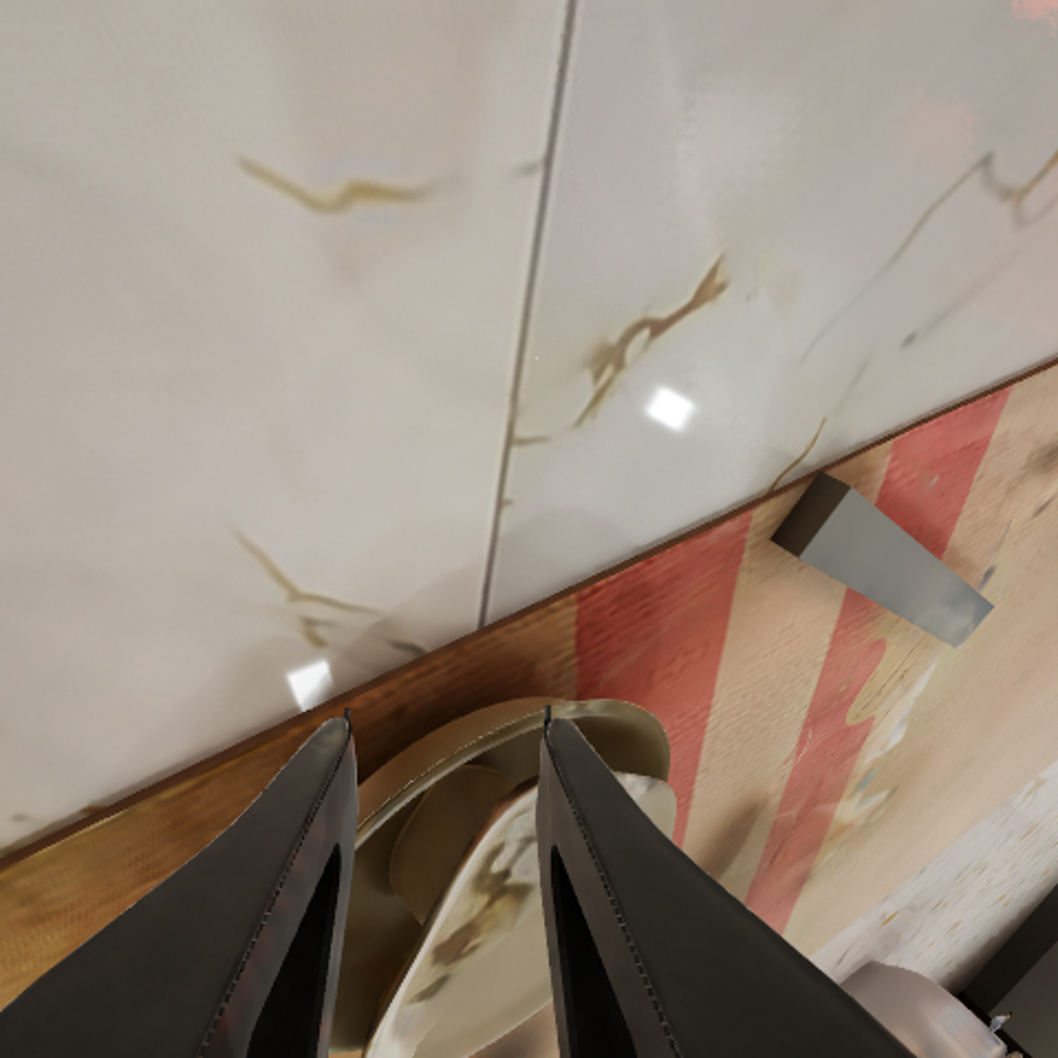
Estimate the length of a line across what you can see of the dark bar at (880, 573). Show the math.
Actual size ~ 3.5 cm
Edges: (866, 597), (906, 533)
Apparent size = sqrt((906 - 866)**2 + (597 - 533)**2) = 75 px
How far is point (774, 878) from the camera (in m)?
0.596
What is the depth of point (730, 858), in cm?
51.3
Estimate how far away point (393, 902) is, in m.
0.309
